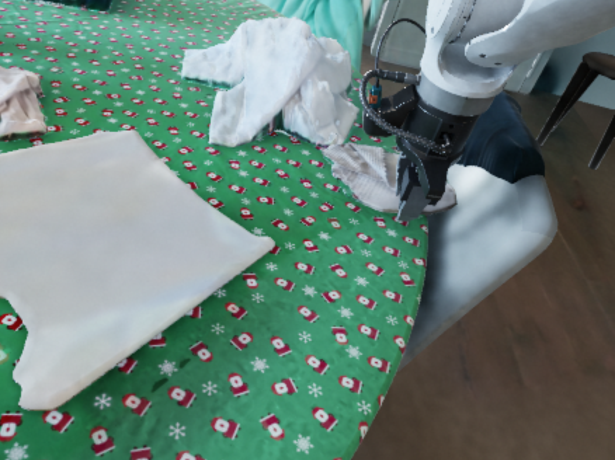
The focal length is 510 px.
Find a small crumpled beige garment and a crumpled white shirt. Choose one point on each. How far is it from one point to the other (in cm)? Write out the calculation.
Small crumpled beige garment: pixel (17, 96), depth ≈ 64.9 cm
Crumpled white shirt: pixel (292, 73), depth ≈ 73.0 cm
Gap across the image ≈ 35.9 cm
Depth gap = 73.0 − 64.9 = 8.1 cm
Distance = √(gap across the image² + depth gap²) = √(35.9² + 8.1²) = 36.8 cm
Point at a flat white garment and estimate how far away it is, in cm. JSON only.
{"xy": [90, 282], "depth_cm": 45.4}
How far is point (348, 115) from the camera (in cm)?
79.1
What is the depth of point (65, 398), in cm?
36.8
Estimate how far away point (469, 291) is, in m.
0.552
